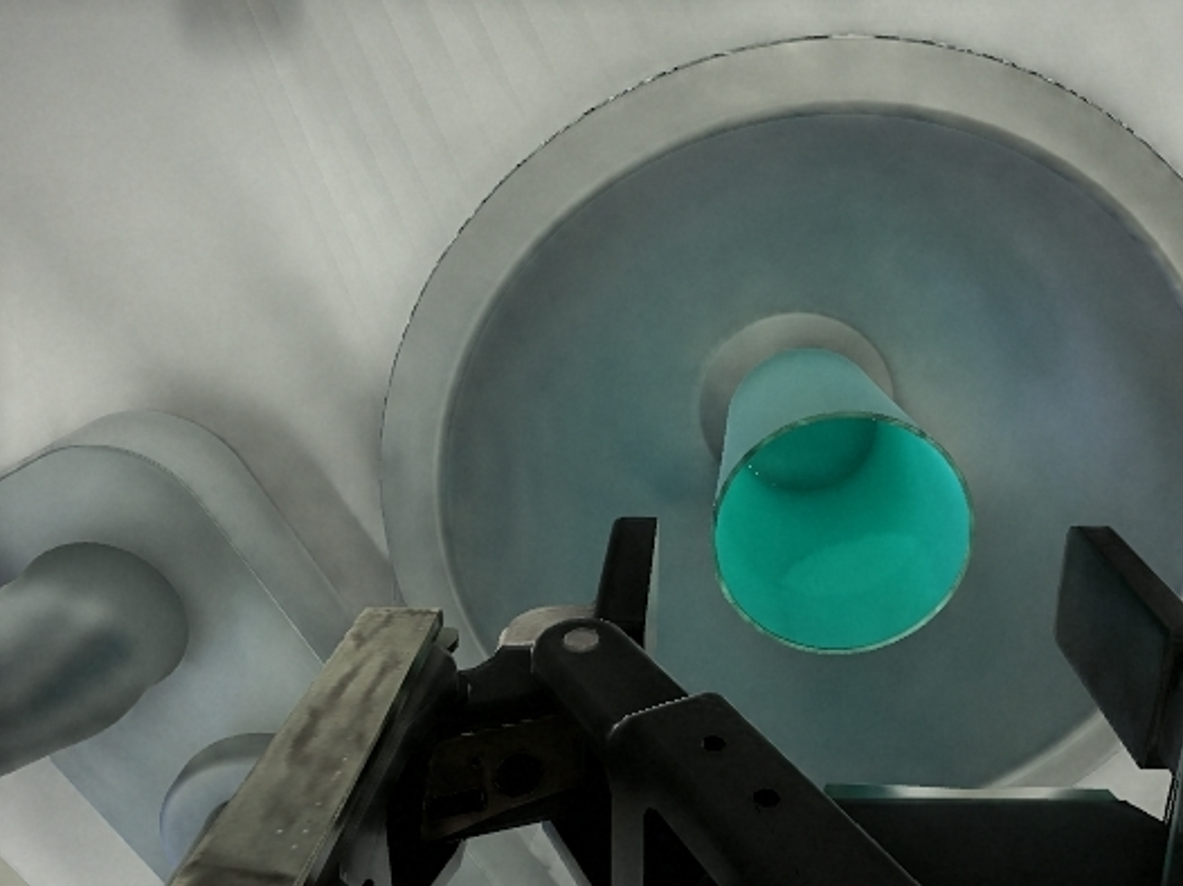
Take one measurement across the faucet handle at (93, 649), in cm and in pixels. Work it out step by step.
Actual size ≈ 3.2 cm
Edges: (93, 542), (93, 735)
Apparent size = 735 - 542 = 193 px
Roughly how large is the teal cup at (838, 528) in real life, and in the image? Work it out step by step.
Actual size ≈ 5.9 cm
Edges: (726, 422), (932, 617)
Apparent size = √((932 - 726)² + (617 - 422)²) = 284 px
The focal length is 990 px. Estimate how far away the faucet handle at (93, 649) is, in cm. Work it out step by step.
Depth = focal length × actual size / apparent size = 990 × 3.2 / 193 = 16.4 cm
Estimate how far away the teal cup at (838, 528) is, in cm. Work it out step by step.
Depth = focal length × actual size / apparent size = 990 × 5.9 / 284 = 20.6 cm
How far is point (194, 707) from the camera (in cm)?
18.1
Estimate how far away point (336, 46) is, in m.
0.157
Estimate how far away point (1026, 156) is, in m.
0.164
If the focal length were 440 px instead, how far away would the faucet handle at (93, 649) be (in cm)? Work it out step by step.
Depth = focal length × actual size / apparent size = 440 × 3.2 / 193 = 7.3 cm
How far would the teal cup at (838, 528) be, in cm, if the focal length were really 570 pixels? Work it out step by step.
Depth = focal length × actual size / apparent size = 570 × 5.9 / 284 = 11.8 cm
